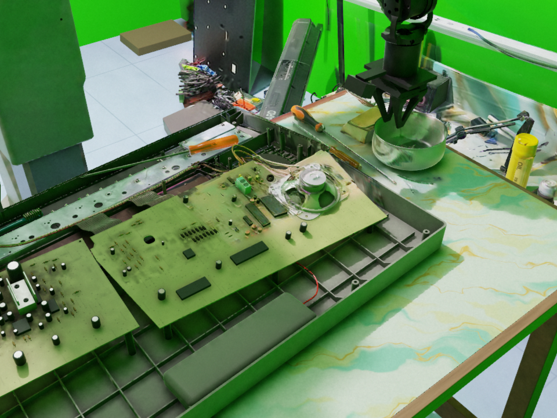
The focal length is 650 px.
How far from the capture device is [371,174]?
1103 millimetres

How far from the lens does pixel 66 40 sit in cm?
115.6

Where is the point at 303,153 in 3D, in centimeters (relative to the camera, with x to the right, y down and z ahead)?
(4.3, -9.7, 113.4)

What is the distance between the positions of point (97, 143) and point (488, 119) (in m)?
1.58

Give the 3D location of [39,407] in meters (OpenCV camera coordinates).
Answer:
(-0.274, 0.227, 0.744)

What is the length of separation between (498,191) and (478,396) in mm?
874

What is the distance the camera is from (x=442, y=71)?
2330 millimetres

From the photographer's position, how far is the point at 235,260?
862 millimetres

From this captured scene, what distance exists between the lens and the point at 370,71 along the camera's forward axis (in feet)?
3.33

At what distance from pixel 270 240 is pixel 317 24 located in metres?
1.89

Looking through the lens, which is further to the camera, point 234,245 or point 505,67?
point 505,67

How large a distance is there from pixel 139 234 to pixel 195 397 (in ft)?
0.82

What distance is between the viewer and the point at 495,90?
217.7cm

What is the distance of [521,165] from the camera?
1831 mm

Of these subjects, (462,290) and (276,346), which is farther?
(462,290)

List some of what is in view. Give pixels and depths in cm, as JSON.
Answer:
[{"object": "loudspeaker", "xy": [316, 186], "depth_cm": 94.3}, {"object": "large green circuit board", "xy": [211, 234], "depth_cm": 89.2}, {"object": "long dark grey casing", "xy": [304, 51], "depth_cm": 240.2}]

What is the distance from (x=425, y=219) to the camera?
957 mm

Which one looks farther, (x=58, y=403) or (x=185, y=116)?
(x=185, y=116)
